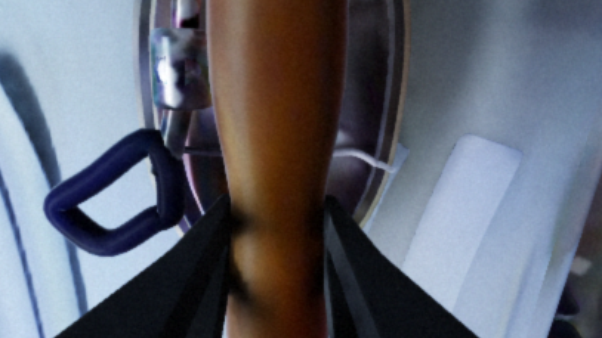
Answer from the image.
Is the white fabric strip at (9, 158) on the left or right of the gripper as seen in the photo?
1. left
2. right
1
How far does the hand need to go straight ahead to be even with the white fabric strip at (9, 158)?
1. 0.247 m
2. 0.109 m
3. 0.164 m
4. 0.371 m
2
